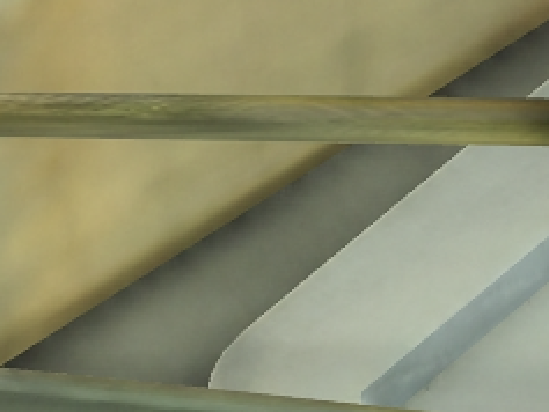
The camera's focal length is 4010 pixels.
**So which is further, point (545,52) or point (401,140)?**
point (545,52)

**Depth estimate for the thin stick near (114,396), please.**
approximately 492 millimetres

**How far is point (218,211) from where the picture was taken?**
approximately 543 millimetres

